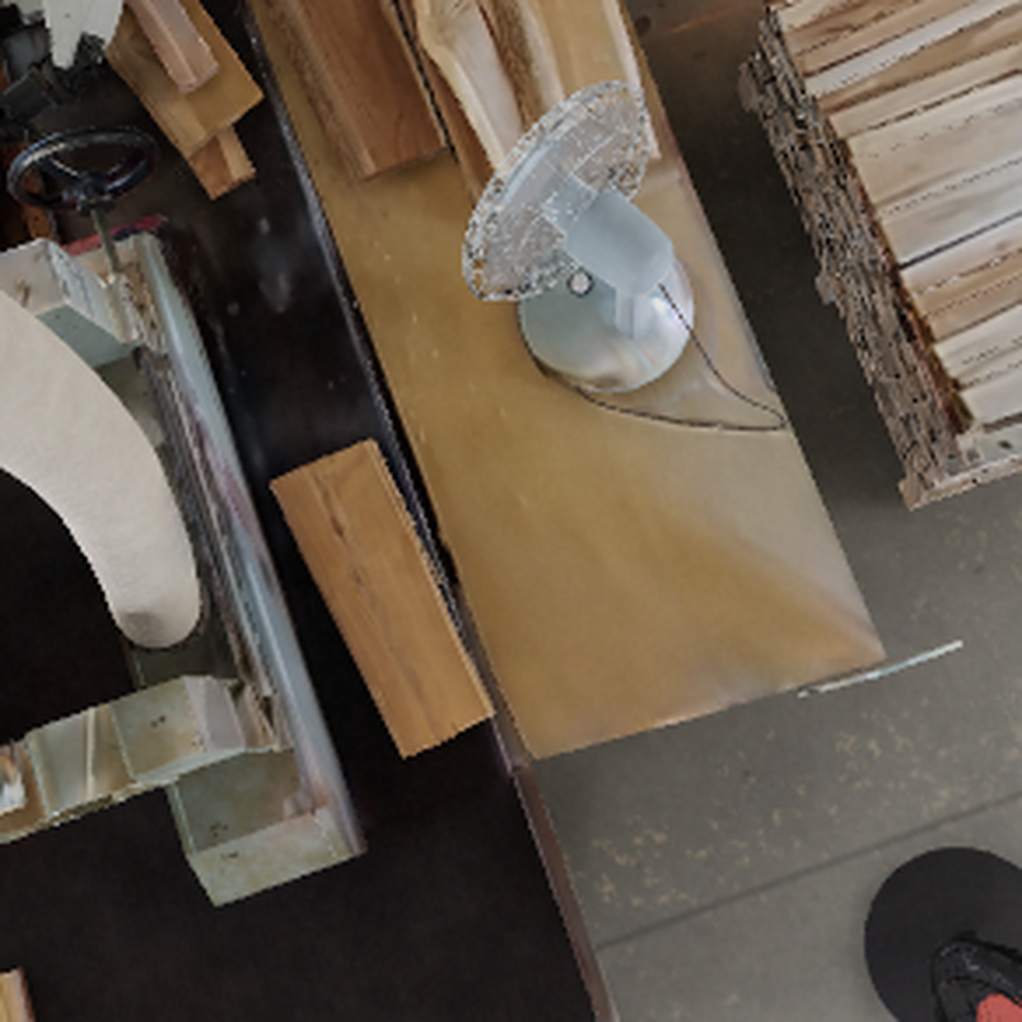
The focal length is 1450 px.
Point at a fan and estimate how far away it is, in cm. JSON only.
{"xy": [610, 253], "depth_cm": 188.8}
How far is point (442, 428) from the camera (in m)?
2.279
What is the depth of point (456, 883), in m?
2.145
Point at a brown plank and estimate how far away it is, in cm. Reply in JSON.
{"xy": [348, 547], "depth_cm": 221.6}
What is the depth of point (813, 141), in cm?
296.8
